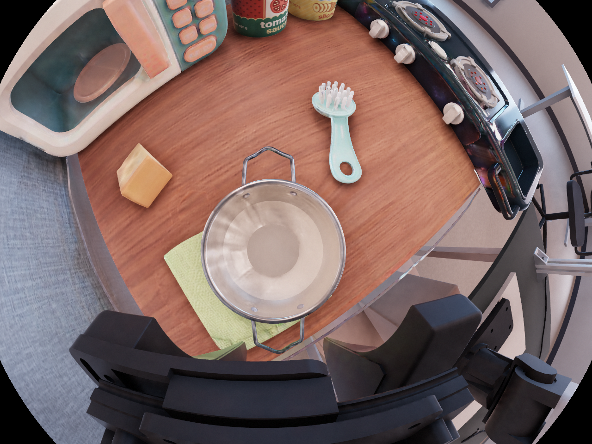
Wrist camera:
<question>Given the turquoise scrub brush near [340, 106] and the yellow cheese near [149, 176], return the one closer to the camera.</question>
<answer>Of the two, the turquoise scrub brush near [340, 106] and the yellow cheese near [149, 176], the one nearest the camera is the yellow cheese.</answer>
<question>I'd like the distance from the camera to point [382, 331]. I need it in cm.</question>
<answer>Looking through the camera, point [382, 331] is about 64.0cm away.</answer>
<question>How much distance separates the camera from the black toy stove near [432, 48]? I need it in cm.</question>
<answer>The depth of the black toy stove near [432, 48] is 17.4cm.</answer>
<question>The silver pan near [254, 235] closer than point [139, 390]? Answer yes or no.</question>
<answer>No.</answer>
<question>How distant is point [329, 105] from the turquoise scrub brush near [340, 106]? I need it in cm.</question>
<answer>Between the turquoise scrub brush near [340, 106] and point [329, 105], the distance is 1.0cm.</answer>
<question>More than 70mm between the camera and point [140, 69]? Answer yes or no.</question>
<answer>Yes.</answer>
